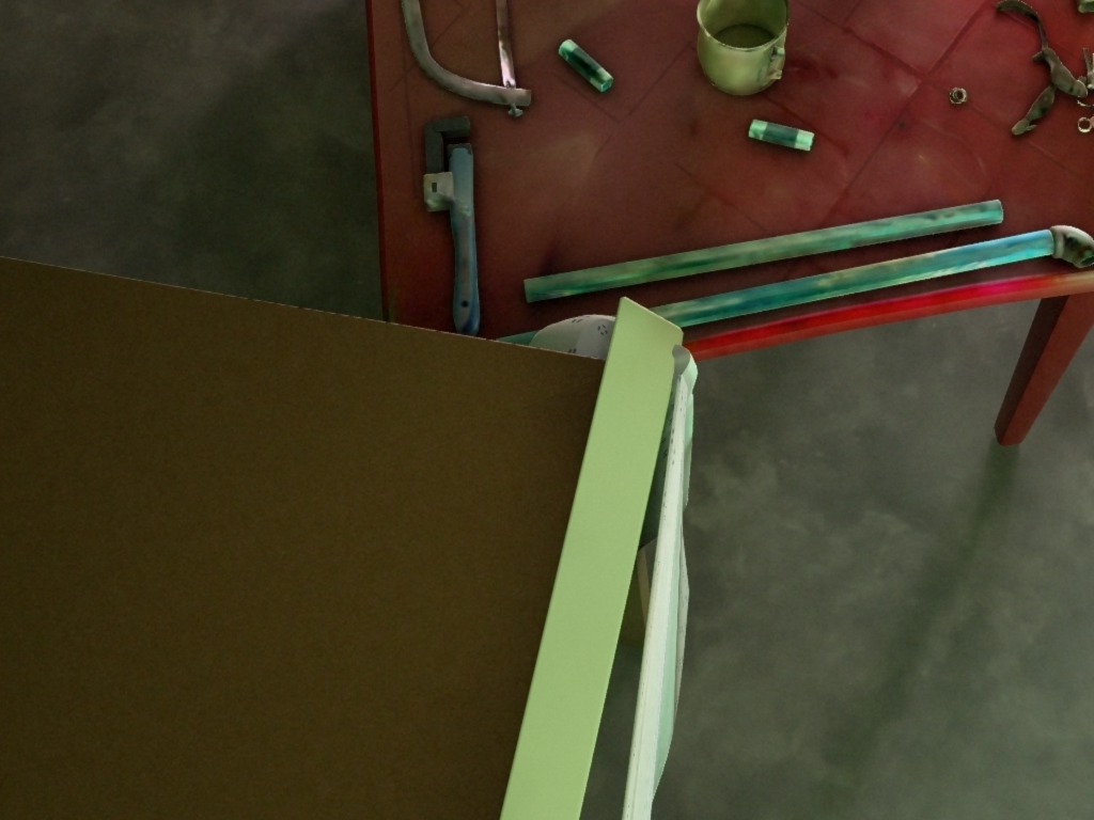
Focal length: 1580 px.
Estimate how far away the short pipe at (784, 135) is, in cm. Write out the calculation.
Real size ≈ 7.0 cm
Edges: (750, 127), (811, 142)
Apparent size = √((811 - 750)² + (142 - 127)²) = 63 px
Distance = focal length × real size / apparent size = 1580 × 7.0 / 63 = 175.6 cm
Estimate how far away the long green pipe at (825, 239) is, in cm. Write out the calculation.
Real size ≈ 51.8 cm
Edges: (524, 291), (1002, 210)
Apparent size = √((1002 - 524)² + (291 - 210)²) = 485 px
Distance = focal length × real size / apparent size = 1580 × 51.8 / 485 = 168.8 cm
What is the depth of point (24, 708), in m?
1.324
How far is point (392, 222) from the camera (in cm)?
177.2
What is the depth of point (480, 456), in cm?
136.3
